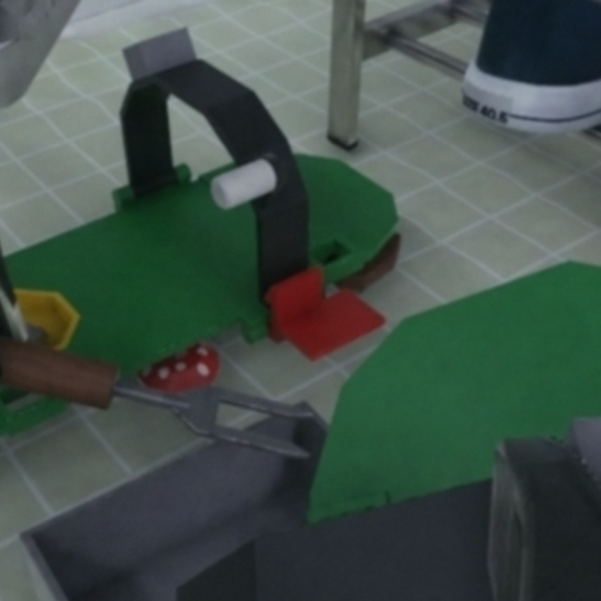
- more remote of the point at (549, 301) and the fork at (189, 406): the fork at (189, 406)
- viewer distance to the point at (510, 375): 23.6 centimeters
- measured depth of the point at (343, 85): 61.2 centimeters
- farther-by the point at (431, 3) vs the point at (231, 211): 12.4 centimeters
- distance from camera to the point at (576, 552): 8.7 centimeters
- real distance the point at (431, 3) to the fork at (189, 406): 38.2 centimeters
- the point at (352, 157) distance to camera: 63.7 centimeters
